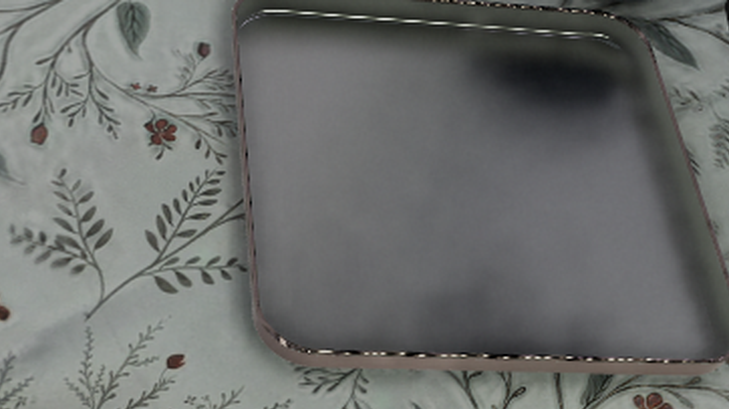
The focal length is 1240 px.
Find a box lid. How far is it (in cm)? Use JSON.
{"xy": [566, 196], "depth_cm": 50.5}
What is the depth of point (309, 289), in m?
0.46
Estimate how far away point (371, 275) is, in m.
0.47
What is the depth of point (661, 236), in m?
0.50
